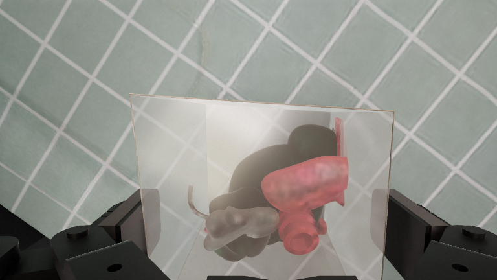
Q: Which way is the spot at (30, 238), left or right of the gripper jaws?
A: I'd say left.
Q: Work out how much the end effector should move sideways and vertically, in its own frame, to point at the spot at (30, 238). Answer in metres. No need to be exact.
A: Shift 0.19 metres to the left and 0.07 metres down.
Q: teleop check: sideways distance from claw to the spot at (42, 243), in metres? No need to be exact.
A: Roughly 0.19 metres to the left.
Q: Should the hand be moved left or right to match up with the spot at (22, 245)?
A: Left for the spot at (22, 245).
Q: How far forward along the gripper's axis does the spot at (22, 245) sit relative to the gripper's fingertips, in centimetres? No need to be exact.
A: Approximately 10 centimetres.
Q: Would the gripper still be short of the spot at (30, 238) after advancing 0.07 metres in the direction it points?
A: Yes.
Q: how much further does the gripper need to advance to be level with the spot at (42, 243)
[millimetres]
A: 129 millimetres ahead.
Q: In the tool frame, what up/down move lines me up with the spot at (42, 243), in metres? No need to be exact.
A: It's 0.08 metres down.
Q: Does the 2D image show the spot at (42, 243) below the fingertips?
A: Yes.
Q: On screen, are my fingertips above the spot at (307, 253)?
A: Yes.
